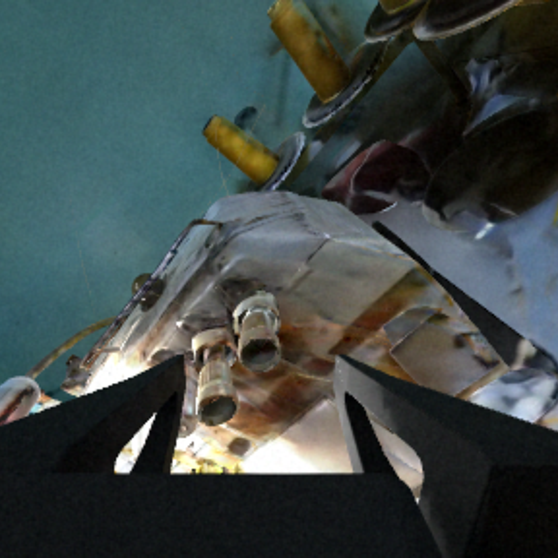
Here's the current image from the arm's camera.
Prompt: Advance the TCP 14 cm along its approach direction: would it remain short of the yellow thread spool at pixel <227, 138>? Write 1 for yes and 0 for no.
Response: 1

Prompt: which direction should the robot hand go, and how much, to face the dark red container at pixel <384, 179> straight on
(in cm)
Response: You'd go 15.4 cm right and 5.0 cm up.

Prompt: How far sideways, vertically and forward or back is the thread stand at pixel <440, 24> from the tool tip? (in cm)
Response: 10.4 cm right, 14.6 cm up and 12.0 cm forward.

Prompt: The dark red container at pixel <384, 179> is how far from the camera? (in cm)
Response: 40.1 cm, roughly.

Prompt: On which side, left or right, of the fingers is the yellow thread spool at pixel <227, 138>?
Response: From what I can see, left.

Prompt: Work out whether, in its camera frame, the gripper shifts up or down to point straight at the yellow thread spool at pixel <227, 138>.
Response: Shift up.

